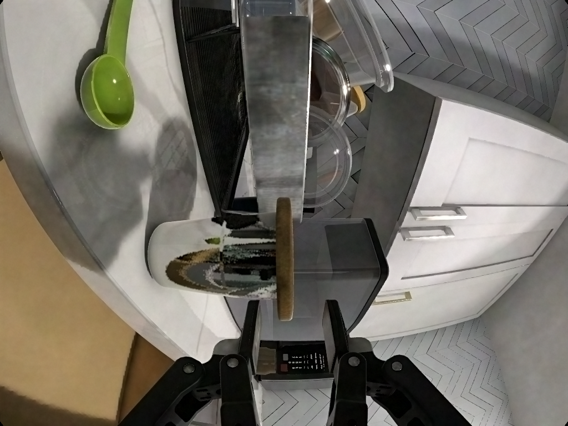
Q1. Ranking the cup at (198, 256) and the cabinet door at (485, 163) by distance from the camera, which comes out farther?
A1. The cabinet door is deeper.

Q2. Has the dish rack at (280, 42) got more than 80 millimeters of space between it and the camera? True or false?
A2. true

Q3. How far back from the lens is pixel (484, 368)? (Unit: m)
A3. Close to 0.819 meters.

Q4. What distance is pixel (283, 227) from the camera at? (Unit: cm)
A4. Estimated at 15.0 centimeters.

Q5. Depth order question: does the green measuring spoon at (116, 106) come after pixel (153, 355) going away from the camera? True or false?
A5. false

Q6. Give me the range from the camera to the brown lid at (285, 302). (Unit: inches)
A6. I'd say 5.7 inches.

